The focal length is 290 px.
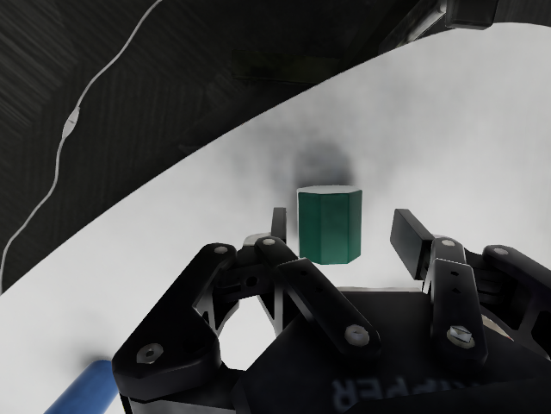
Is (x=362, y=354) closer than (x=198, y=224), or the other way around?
(x=362, y=354)

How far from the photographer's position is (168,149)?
2.905ft

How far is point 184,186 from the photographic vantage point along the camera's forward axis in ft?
0.649

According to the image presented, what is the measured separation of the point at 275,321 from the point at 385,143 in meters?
0.137

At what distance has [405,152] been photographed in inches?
7.48

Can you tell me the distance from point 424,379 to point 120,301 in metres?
0.206

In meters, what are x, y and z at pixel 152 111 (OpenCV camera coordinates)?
(-0.348, -0.271, 0.869)

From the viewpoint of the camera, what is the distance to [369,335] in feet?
0.228

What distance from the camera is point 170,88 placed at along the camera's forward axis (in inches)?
33.74

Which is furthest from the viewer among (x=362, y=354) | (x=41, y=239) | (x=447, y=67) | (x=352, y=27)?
(x=41, y=239)

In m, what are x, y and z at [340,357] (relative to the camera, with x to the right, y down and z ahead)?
(0.015, 0.035, 0.067)

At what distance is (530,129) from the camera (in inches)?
7.28

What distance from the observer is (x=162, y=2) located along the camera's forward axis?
0.821m

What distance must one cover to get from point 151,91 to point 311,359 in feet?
3.079

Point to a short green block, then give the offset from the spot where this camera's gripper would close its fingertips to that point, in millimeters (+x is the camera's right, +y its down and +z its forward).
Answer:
[335,217], offset (-3, -1, -10)

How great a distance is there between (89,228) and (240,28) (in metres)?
0.800

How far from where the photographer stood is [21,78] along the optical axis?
866mm

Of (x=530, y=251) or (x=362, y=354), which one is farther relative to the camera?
(x=530, y=251)
